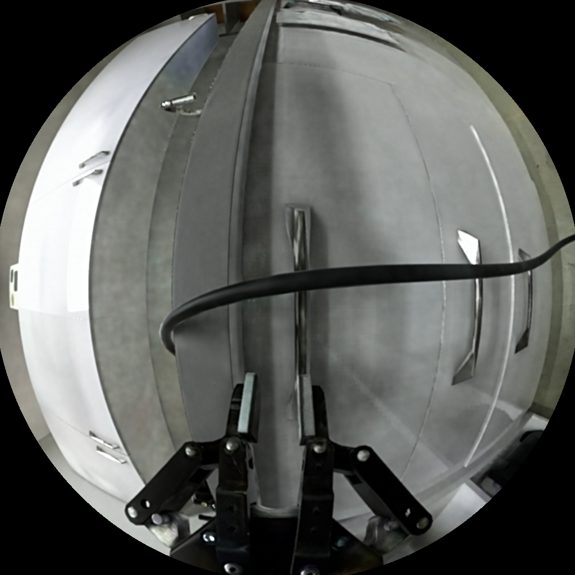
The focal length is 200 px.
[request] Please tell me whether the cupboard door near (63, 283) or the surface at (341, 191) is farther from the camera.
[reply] cupboard door near (63, 283)
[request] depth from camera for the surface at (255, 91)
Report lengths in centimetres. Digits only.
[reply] 16.9
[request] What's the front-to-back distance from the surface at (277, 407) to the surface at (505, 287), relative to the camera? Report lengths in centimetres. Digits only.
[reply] 2.4
